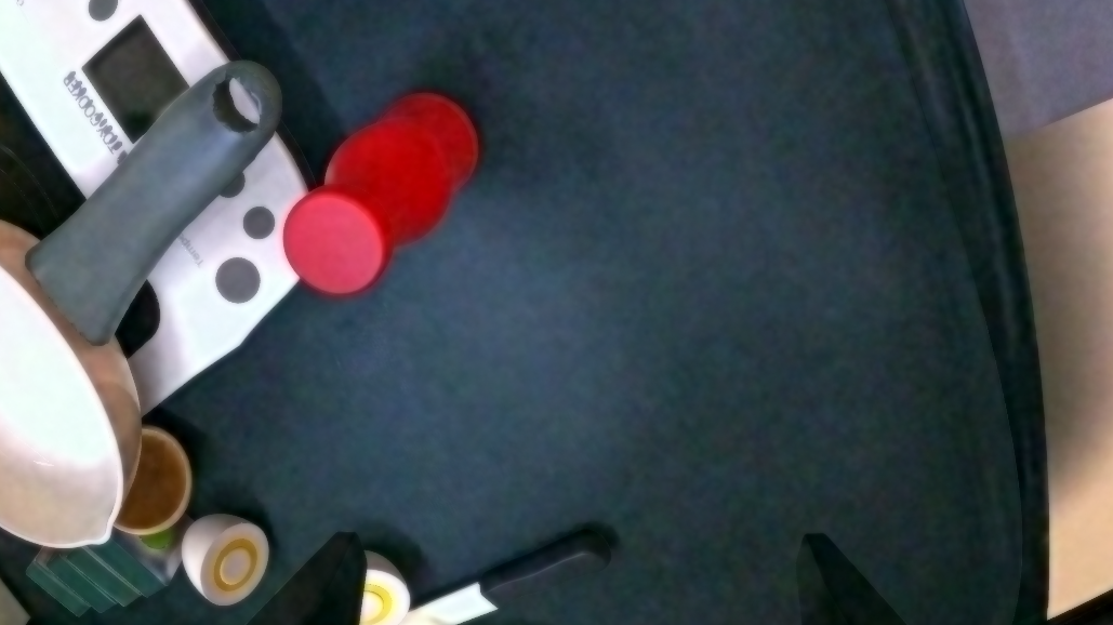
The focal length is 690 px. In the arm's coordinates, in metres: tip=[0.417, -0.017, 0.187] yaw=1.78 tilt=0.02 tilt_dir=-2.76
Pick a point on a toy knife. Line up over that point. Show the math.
Toy knife: pixel (548, 562)
Spot straight below the gripper: (589, 317)
Error right in the image: about -0.017 m
Error up in the image: about -0.098 m
Image right, in the arm's axes = (cos(yaw), sin(yaw)) = (cos(1.78), sin(1.78)) = (-0.208, 0.978)
Image up, in the arm's axes = (-sin(yaw), cos(yaw)) = (-0.978, -0.208)
Move = error right * image right + error up * image up = -0.017 * (-0.208, 0.978) + (-0.098) * (-0.978, -0.208) = (0.099, 0.004) m
New position = tip + move = (0.417, -0.017) + (0.099, 0.004) = (0.516, -0.013) m
Distance to move = sqrt(0.099^2 + 0.004^2) = 0.099 m
Lined up to begin with (within 0.02 m)? 0.099 >= 0.02, so no
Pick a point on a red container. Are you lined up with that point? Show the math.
Red container: pixel (387, 173)
Spot straight below the gripper: (589, 317)
Error right in the image: about -0.039 m
Error up in the image: about 0.063 m
Image right, in the arm's axes = (cos(yaw), sin(yaw)) = (cos(1.78), sin(1.78)) = (-0.208, 0.978)
Image up, in the arm's axes = (-sin(yaw), cos(yaw)) = (-0.978, -0.208)
Move = error right * image right + error up * image up = -0.039 * (-0.208, 0.978) + 0.063 * (-0.978, -0.208) = (-0.054, -0.051) m
New position = tip + move = (0.417, -0.017) + (-0.054, -0.051) = (0.363, -0.068) m
Distance to move = sqrt((-0.054)^2 + (-0.051)^2) = 0.074 m
Lined up (within 0.02 m)? 0.074 >= 0.02, so no
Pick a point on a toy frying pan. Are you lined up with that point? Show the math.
Toy frying pan: pixel (17, 341)
Spot straight below the gripper: (589, 317)
Error right in the image: about -0.189 m
Error up in the image: about 0.019 m, after correcting for the viewing angle (in raw pixels, the point is below the landing spot)
Image right, in the arm's axes = (cos(yaw), sin(yaw)) = (cos(1.78), sin(1.78)) = (-0.208, 0.978)
Image up, in the arm's axes = (-sin(yaw), cos(yaw)) = (-0.978, -0.208)
Move = error right * image right + error up * image up = -0.189 * (-0.208, 0.978) + 0.019 * (-0.978, -0.208) = (0.021, -0.189) m
New position = tip + move = (0.417, -0.017) + (0.021, -0.189) = (0.438, -0.206) m
Distance to move = sqrt(0.021^2 + (-0.189)^2) = 0.190 m
Lined up (within 0.02 m)? 0.190 >= 0.02, so no
